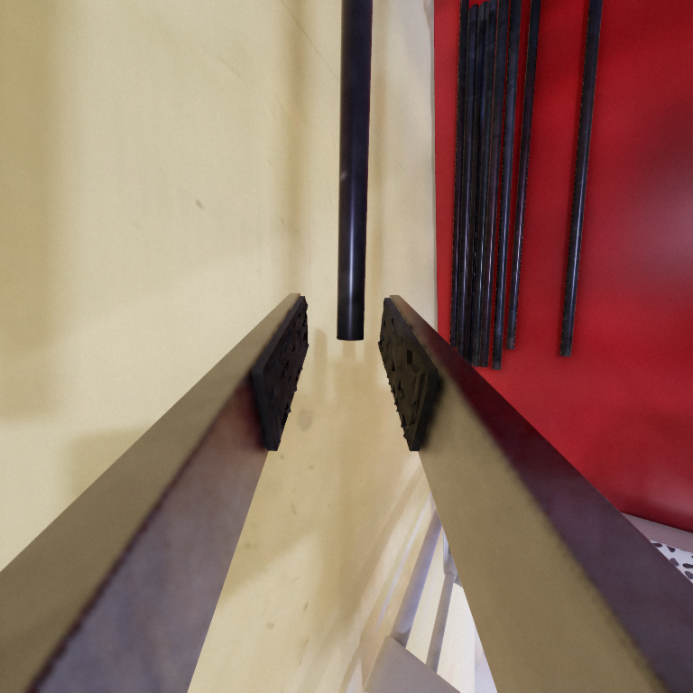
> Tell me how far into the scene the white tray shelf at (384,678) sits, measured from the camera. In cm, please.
17.6
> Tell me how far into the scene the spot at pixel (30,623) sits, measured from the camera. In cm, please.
1.4
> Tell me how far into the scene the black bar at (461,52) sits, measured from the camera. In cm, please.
32.7
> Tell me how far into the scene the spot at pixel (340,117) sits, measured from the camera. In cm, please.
7.4
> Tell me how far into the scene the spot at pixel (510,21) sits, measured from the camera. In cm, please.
29.7
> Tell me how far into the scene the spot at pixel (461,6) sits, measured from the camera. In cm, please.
32.1
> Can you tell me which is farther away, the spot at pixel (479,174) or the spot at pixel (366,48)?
spot at pixel (479,174)
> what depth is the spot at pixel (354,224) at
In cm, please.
7.5
